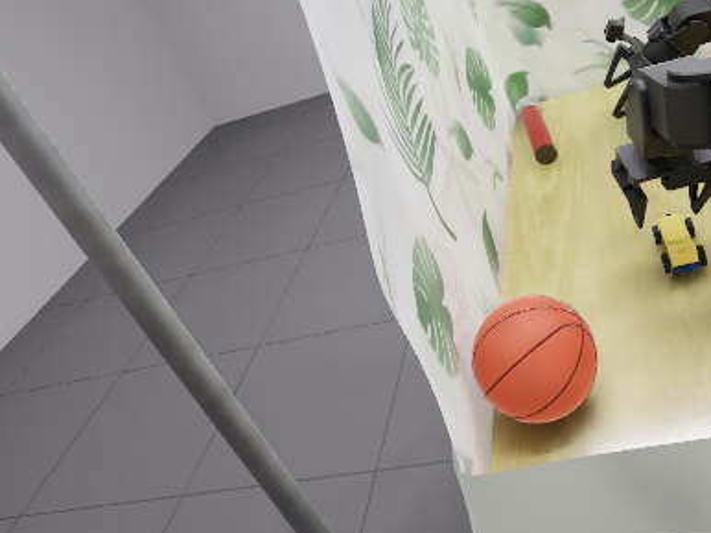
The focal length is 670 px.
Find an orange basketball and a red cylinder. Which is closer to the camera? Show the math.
Orange basketball: pixel (535, 382), depth ≈ 64.0 cm
Red cylinder: pixel (538, 133), depth ≈ 120.6 cm
Compare the depths: 64.0 < 120.6
Answer: orange basketball
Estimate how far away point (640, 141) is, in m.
0.715
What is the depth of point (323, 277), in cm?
263.6
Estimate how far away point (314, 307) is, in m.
2.479
